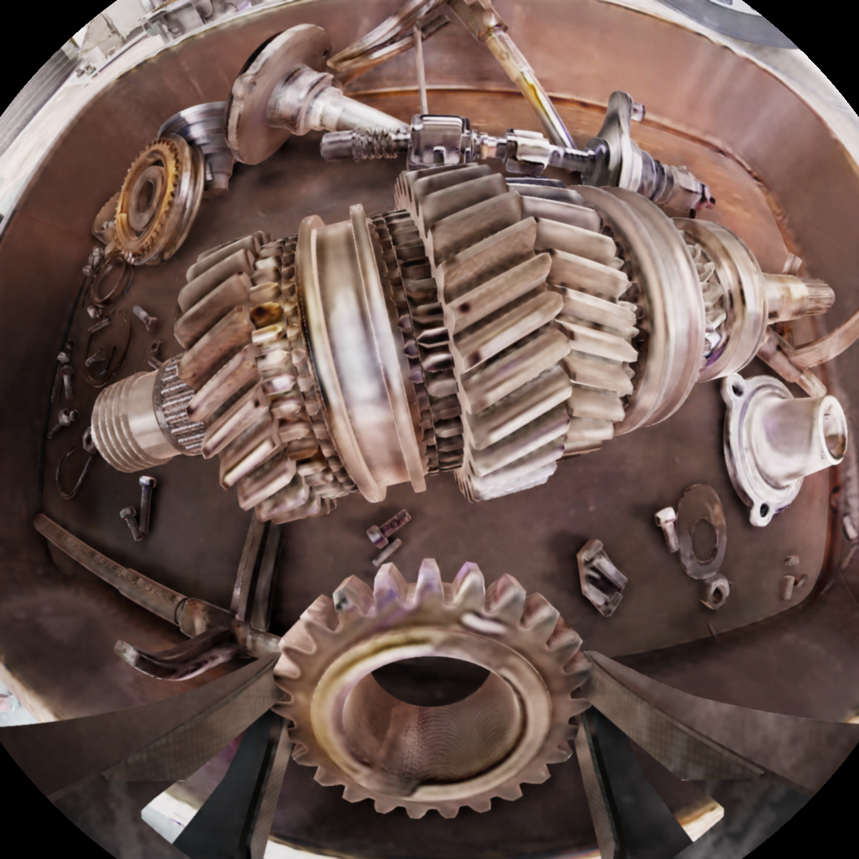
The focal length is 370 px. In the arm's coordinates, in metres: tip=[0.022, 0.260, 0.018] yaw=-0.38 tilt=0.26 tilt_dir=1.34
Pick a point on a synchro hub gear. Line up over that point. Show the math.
Synchro hub gear: pixel (156, 174)
Where the gripper would land: (437, 591)
Error right in the picture ≈ -0.177 m
Error up in the picture ≈ 0.230 m
Picture right, in the arm's axes = (cos(yaw), sin(yaw)) = (cos(-0.38), sin(-0.38)) = (0.929, -0.371)
Picture up, in the arm's axes = (-sin(yaw), cos(yaw)) = (0.371, 0.929)
Move = error right * picture right + error up * picture up = -0.177 * (0.929, -0.371) + 0.230 * (0.371, 0.929) = (-0.079, 0.279) m
Target = tip + move = (0.022, 0.260) + (-0.079, 0.279) = (-0.057, 0.539) m
Distance to move = sqrt((-0.079)^2 + 0.279^2) = 0.290 m
Lined up before moving (within 0.02 m)? 0.290 >= 0.02, so no
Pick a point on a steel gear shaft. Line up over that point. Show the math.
Steel gear shaft: pixel (462, 369)
Where the gripper would land: (437, 591)
Error right in the picture ≈ 0.006 m
Error up in the picture ≈ 0.071 m
Picture right, in the arm's axes = (cos(yaw), sin(yaw)) = (cos(-0.38), sin(-0.38)) = (0.929, -0.371)
Picture up, in the arm's axes = (-sin(yaw), cos(yaw)) = (0.371, 0.929)
Move = error right * picture right + error up * picture up = 0.006 * (0.929, -0.371) + 0.071 * (0.371, 0.929) = (0.032, 0.064) m
Target = tip + move = (0.022, 0.260) + (0.032, 0.064) = (0.054, 0.324) m
Distance to move = sqrt(0.032^2 + 0.064^2) = 0.072 m
Lined up before moving (within 0.02 m)? 0.072 >= 0.02, so no
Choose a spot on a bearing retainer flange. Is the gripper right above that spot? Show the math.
Bearing retainer flange: pixel (777, 469)
Where the gripper would land: (437, 591)
Error right in the picture ≈ 0.173 m
Error up in the picture ≈ 0.049 m
Picture right, in the arm's axes = (cos(yaw), sin(yaw)) = (cos(-0.38), sin(-0.38)) = (0.929, -0.371)
Picture up, in the arm's axes = (-sin(yaw), cos(yaw)) = (0.371, 0.929)
Move = error right * picture right + error up * picture up = 0.173 * (0.929, -0.371) + 0.049 * (0.371, 0.929) = (0.179, -0.019) m
Target = tip + move = (0.022, 0.260) + (0.179, -0.019) = (0.201, 0.241) m
Distance to move = sqrt(0.179^2 + (-0.019)^2) = 0.180 m
Lined up (within 0.02 m)? 0.180 >= 0.02, so no
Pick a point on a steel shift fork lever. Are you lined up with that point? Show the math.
Steel shift fork lever: pixel (254, 571)
Where the gripper would land: (437, 591)
Error right in the picture ≈ -0.081 m
Error up in the picture ≈ 0.008 m
Picture right, in the arm's axes = (cos(yaw), sin(yaw)) = (cos(-0.38), sin(-0.38)) = (0.929, -0.371)
Picture up, in the arm's axes = (-sin(yaw), cos(yaw)) = (0.371, 0.929)
Move = error right * picture right + error up * picture up = -0.081 * (0.929, -0.371) + 0.008 * (0.371, 0.929) = (-0.072, 0.037) m
Target = tip + move = (0.022, 0.260) + (-0.072, 0.037) = (-0.050, 0.297) m
Distance to move = sqrt((-0.072)^2 + 0.037^2) = 0.081 m
Lined up (within 0.02 m)? 0.081 >= 0.02, so no
